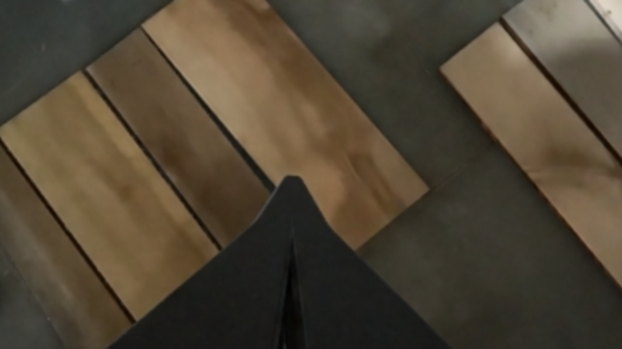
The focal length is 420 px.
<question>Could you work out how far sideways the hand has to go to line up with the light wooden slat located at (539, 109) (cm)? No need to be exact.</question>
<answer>17 cm right</answer>
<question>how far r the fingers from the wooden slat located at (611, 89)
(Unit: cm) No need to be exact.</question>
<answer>29 cm</answer>
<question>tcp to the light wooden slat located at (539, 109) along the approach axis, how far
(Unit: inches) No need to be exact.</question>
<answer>7 in</answer>
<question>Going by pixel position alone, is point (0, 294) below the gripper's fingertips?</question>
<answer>Yes</answer>
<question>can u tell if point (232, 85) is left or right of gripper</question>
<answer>Left</answer>
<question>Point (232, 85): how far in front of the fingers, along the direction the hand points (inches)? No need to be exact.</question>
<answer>7 in</answer>
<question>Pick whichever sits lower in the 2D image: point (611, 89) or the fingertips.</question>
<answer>The fingertips</answer>
